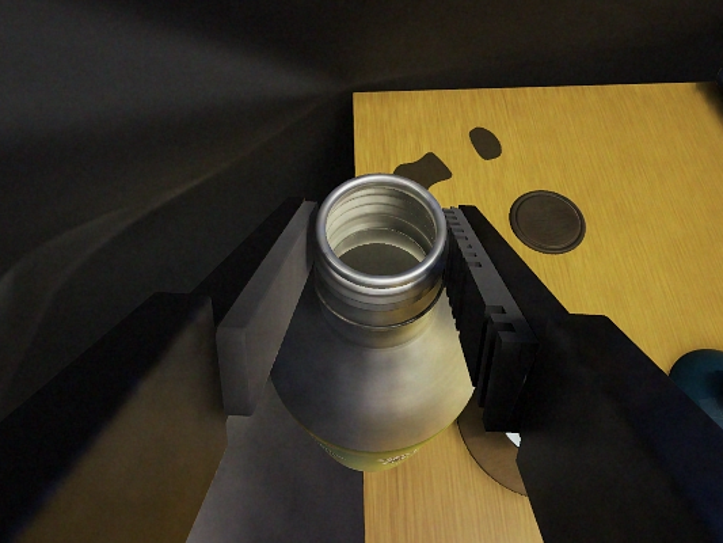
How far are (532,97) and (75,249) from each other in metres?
0.49

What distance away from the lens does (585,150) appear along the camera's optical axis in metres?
0.38

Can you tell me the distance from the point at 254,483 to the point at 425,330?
98.7 cm

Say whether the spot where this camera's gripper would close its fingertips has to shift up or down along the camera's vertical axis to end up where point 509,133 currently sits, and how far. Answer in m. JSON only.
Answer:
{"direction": "up", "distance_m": 0.113}

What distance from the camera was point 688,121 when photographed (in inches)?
15.29

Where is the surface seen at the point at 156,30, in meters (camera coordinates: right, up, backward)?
(-0.125, 0.148, -0.273)

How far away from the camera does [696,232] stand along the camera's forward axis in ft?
1.11

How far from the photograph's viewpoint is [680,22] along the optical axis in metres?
0.42

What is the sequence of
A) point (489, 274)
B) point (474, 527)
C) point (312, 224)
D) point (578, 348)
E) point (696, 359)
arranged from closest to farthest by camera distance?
point (578, 348), point (489, 274), point (312, 224), point (474, 527), point (696, 359)

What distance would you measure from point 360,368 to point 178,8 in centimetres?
26.7

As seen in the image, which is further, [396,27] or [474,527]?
[396,27]

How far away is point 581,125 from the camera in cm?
38.9

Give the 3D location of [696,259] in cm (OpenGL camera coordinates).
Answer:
(25.4, 0.9, -32.7)

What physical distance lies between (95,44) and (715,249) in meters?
0.45

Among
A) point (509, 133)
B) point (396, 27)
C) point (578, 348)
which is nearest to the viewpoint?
point (578, 348)

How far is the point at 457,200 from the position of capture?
356 millimetres

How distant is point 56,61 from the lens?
0.25 meters

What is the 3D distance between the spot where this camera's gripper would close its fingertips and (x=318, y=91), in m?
0.35

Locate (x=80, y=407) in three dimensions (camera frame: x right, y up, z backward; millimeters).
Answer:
(-18, -9, -29)

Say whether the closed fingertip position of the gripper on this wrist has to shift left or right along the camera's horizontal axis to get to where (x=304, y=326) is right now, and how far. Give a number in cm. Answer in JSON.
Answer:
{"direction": "left", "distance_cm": 1.8}

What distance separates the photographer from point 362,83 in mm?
417

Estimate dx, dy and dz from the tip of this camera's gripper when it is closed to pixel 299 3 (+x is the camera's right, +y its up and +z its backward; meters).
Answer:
(-0.045, 0.168, -0.196)

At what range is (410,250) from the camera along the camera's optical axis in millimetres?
106

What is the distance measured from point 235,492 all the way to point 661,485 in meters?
1.06

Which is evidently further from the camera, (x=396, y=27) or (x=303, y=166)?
(x=303, y=166)

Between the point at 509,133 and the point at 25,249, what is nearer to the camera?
the point at 509,133
